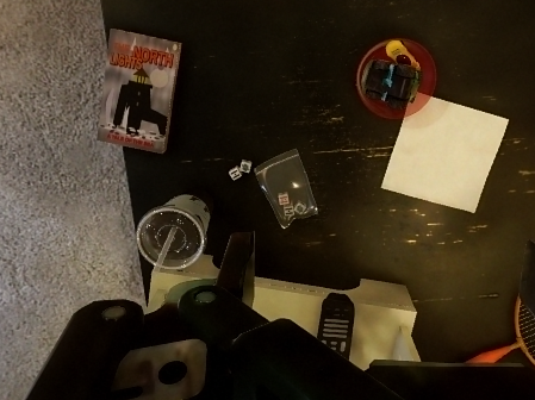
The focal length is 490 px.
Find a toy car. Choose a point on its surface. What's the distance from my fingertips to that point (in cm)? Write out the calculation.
Where the fingertips would meet: pixel (382, 246), depth ≈ 16.8 cm
Toy car: pixel (398, 94), depth ≈ 72.5 cm
Forward = object depth - fingertip depth = 72.5 - 16.8 = 55.7 cm
Right of the fingertips ≈ 11.1 cm
Down from the fingertips ≈ -12.8 cm
Straight-line distance = sqrt(forward^2 + right^2 + down^2) = sqrt(55.7^2 + 11.1^2 + (-12.8)^2) = 58.2 cm
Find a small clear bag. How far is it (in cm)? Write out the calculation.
Location: (287, 187)
Opposite edges: (274, 157), (301, 217)
Span in pixels = sqrt((301 - 274)^2 + (217 - 157)^2) = 66 px
Actual span ≈ 10.9 cm
Depth = focal length * actual span / span in pixels = 490 * 10.9 / 66 = 80.9 cm
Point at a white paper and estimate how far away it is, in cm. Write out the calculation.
Location: (448, 163)
Opposite edges: (429, 201), (460, 104)
Span in pixels = sqrt((460 - 429)^2 + (201 - 104)^2) = 102 px
Actual span ≈ 16.6 cm
Depth = focal length * actual span / span in pixels = 490 * 16.6 / 102 = 79.7 cm
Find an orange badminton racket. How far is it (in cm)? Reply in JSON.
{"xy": [496, 355], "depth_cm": 86.9}
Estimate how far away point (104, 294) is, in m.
1.271
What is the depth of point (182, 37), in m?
0.753
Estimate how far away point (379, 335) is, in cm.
77.7
